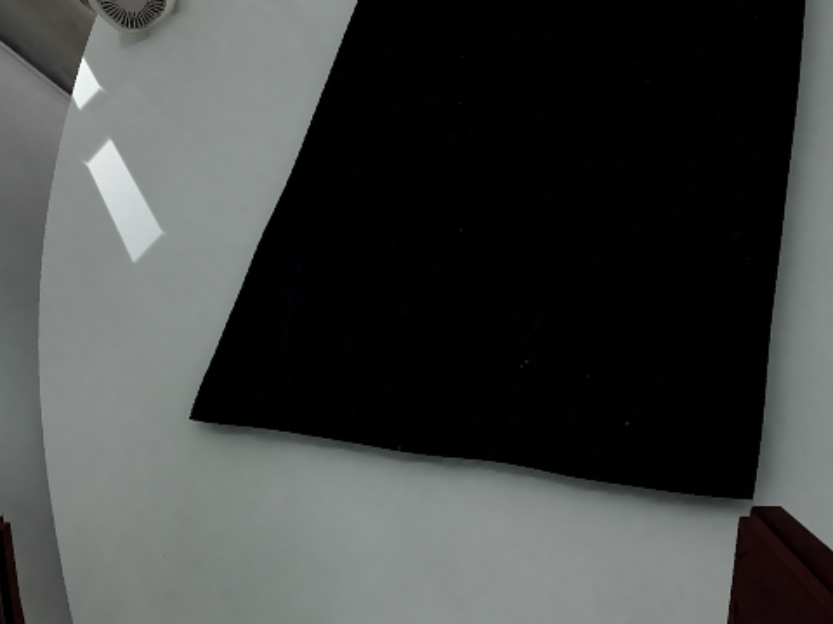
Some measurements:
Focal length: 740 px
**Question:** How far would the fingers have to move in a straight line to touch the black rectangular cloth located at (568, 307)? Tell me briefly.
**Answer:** 18.4 centimetres away.

